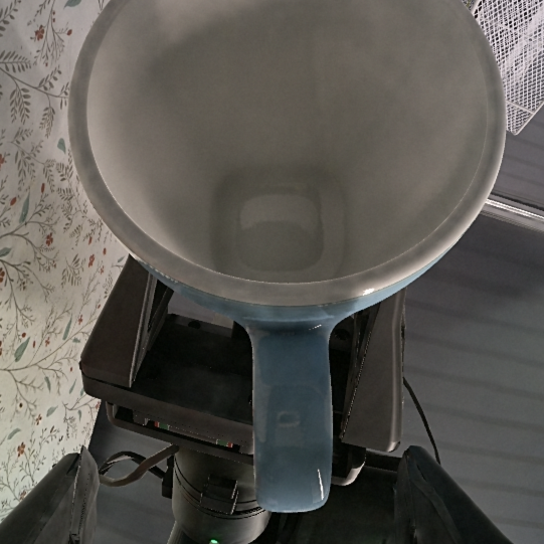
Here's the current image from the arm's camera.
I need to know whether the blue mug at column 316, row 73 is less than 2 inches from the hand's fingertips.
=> no
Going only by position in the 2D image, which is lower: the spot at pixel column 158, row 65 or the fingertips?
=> the fingertips
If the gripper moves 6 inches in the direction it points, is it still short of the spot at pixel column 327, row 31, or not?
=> no
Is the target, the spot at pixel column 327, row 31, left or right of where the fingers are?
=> right
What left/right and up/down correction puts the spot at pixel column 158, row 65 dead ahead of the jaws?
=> left 0.8 inches; up 2.6 inches
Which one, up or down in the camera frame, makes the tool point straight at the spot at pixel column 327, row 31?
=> up
